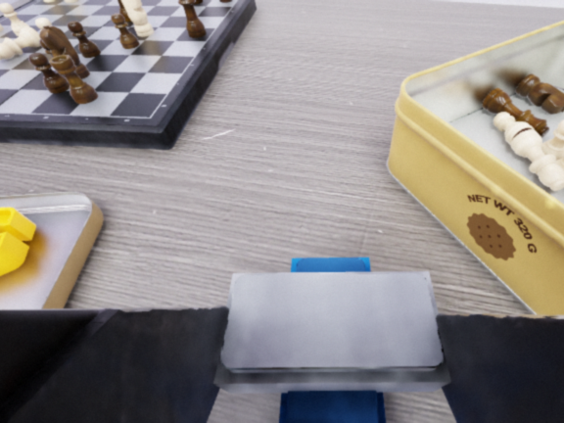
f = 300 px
Question: the move, not forward, that aims the claw at the dark brown chess pawn seen at (89, 50)? Reply in plain English.
Answer: You point straight at the dark brown chess pawn seen at (89, 50) after moving 8.7 inches to the left and 3.2 inches up.

Question: Determine if the end effector, advanced 20 inches along its pointing direction, would still be short of the dark brown chess pawn seen at (89, 50).
Answer: nope

